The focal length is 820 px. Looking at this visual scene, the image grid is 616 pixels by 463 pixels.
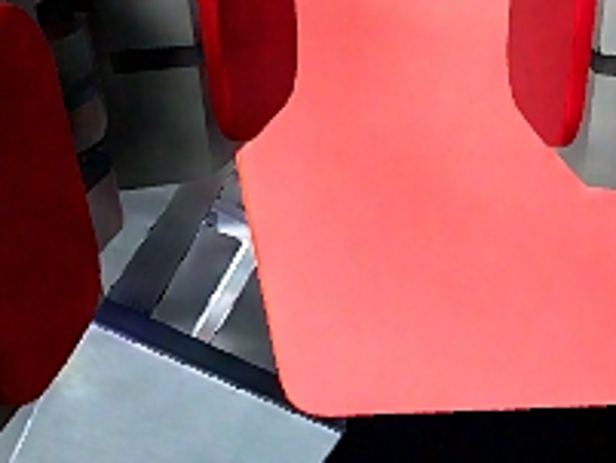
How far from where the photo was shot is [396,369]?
25.5 cm

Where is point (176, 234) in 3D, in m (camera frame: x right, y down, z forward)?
(-0.116, 0.004, 0.779)

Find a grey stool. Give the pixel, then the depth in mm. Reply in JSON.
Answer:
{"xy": [124, 461], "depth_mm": 696}

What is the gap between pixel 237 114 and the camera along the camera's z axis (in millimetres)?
116

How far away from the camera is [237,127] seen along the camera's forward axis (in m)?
0.116

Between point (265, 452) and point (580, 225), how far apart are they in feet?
1.642

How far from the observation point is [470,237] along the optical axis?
230mm

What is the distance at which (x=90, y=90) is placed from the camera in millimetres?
102

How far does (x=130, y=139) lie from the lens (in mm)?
111

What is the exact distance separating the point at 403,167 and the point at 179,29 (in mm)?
123

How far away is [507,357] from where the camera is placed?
0.248m

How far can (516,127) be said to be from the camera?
0.213 meters

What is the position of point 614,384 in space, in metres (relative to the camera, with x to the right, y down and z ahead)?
(0.098, 0.049, 0.249)
